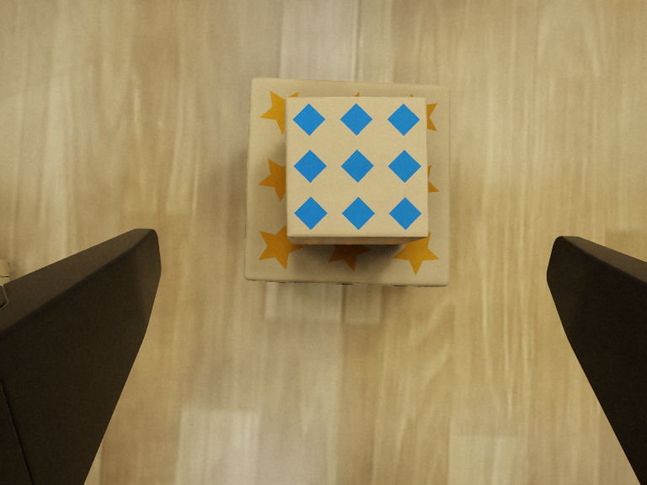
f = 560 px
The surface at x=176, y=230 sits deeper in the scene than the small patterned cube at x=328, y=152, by 8 cm.
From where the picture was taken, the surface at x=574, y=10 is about 20 cm away.
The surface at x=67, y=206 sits 20 cm from the camera.
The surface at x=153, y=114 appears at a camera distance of 20 cm.
